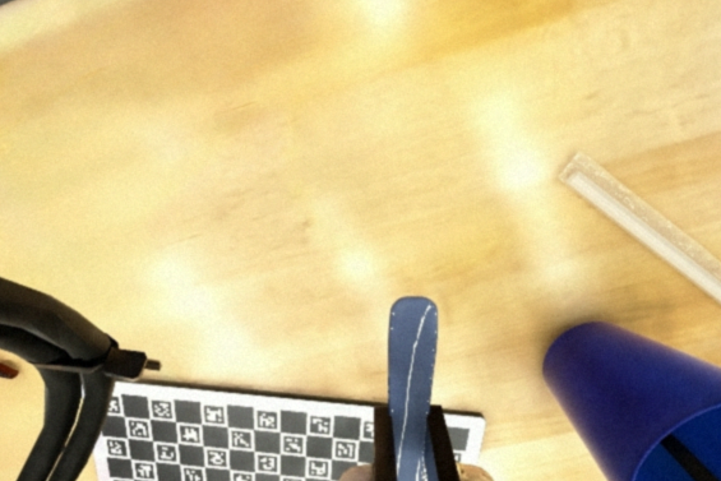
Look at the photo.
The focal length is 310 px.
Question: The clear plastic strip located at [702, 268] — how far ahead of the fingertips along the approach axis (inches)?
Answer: 3.0 inches.

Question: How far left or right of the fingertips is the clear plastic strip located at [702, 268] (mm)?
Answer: Right: 186 millimetres.

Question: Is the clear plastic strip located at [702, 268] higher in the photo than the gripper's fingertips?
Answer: Yes.

